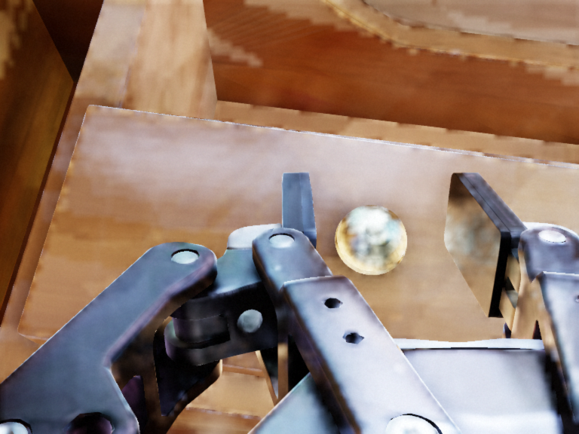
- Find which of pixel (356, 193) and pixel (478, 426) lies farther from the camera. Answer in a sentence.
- That's pixel (356, 193).
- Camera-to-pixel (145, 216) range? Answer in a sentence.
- Pixel (145, 216) sits about 201 millimetres away.
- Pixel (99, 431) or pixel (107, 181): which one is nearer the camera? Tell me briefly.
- pixel (99, 431)
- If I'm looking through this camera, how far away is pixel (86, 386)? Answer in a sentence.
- It's 83 millimetres away.
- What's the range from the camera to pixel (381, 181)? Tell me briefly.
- Somewhere near 207 millimetres.
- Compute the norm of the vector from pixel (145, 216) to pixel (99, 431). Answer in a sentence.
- I get 126 millimetres.
